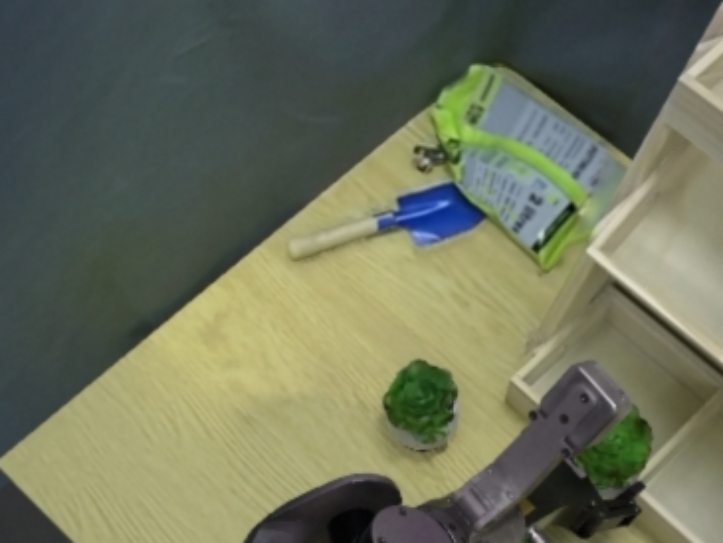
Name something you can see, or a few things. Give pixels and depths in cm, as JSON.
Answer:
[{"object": "blue toy shovel", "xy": [446, 220], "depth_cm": 120.1}, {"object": "green succulent", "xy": [432, 409], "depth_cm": 104.6}]

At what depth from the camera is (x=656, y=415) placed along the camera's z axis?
1101mm

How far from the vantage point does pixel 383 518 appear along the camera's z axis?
2.516 feet

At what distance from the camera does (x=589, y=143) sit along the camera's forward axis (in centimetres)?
123.1

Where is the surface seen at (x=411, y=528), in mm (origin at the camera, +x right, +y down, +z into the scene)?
(31, 159, 771)

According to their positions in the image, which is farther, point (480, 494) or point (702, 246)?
point (702, 246)

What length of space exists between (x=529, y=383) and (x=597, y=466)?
6.47 inches

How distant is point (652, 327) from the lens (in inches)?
43.14

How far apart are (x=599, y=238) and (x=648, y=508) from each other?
235 millimetres

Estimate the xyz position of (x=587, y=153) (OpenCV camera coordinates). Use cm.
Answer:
(21.9, -11.4, 121.7)

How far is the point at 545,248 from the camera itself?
116.4cm

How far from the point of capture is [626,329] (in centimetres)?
112.7

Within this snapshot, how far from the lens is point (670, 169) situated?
949 mm

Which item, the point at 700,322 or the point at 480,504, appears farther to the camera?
the point at 700,322

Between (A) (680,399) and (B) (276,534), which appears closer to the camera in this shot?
(B) (276,534)

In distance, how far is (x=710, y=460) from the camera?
108.0cm

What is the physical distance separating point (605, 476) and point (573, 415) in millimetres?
191

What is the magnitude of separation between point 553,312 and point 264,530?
1.236ft
